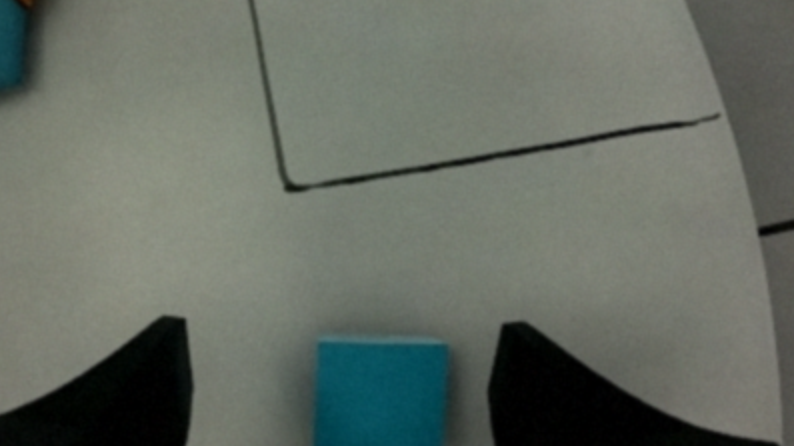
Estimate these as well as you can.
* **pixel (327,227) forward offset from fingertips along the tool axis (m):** 0.092
